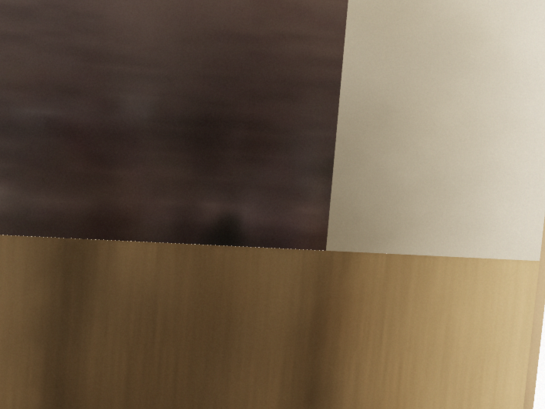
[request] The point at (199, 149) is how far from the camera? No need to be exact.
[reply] Close to 114 centimeters.
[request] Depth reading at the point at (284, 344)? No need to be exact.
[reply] It's roughly 119 centimeters from the lens.
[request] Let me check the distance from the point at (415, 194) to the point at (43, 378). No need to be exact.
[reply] Straight line: 50 centimeters.
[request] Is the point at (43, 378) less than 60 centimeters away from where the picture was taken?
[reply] no
